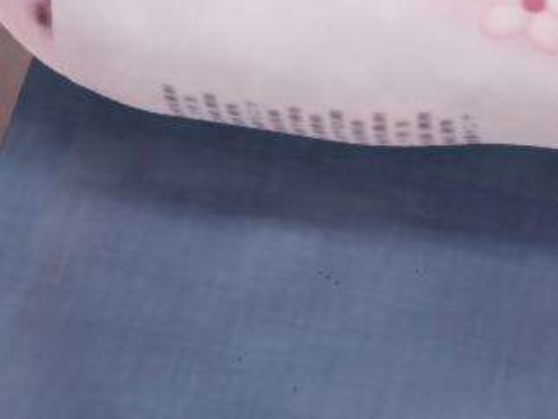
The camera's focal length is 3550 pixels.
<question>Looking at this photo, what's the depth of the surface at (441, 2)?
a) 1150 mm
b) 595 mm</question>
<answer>b)</answer>
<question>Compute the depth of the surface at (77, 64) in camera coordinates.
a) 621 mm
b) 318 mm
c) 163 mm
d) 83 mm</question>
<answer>a)</answer>
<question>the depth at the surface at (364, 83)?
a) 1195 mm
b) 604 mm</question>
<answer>b)</answer>
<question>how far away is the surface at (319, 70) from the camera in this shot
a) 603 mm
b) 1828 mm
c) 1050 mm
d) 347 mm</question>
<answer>a)</answer>
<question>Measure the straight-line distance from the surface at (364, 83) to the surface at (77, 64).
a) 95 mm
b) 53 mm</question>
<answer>b)</answer>
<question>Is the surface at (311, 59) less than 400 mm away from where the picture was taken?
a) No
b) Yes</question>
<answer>a)</answer>
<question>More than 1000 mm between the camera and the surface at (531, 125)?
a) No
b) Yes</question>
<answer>a)</answer>
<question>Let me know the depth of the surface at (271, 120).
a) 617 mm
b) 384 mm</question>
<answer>a)</answer>
